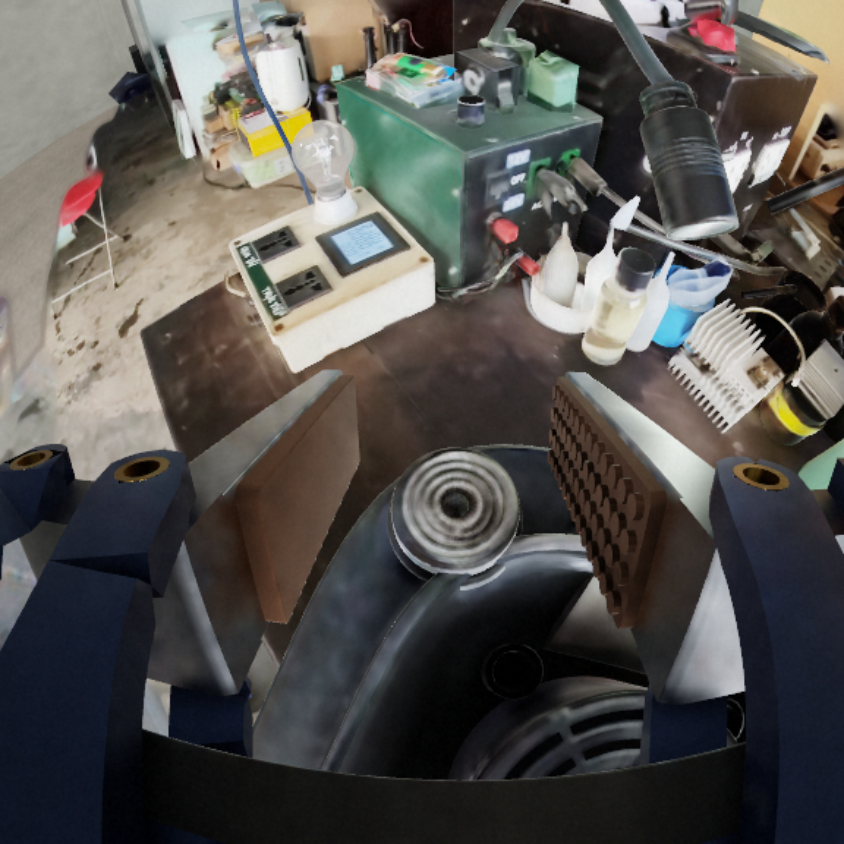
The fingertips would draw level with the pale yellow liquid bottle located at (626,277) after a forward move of 0.26 m.
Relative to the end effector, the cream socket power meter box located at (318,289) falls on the left.
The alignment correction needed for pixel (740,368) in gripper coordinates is 0.25 m to the right and 0.04 m down.
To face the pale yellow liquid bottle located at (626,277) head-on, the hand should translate 0.13 m to the right and 0.03 m up.
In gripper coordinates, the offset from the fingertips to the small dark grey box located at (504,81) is 0.04 m to the right, 0.20 m up and 0.31 m forward.
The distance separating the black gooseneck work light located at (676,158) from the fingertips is 0.17 m.
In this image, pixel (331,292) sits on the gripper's left.
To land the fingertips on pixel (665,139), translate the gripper 0.09 m to the right, 0.10 m up and 0.11 m forward.
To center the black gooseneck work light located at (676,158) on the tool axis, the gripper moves 0.10 m to the right and 0.09 m up.
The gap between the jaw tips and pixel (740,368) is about 0.37 m.
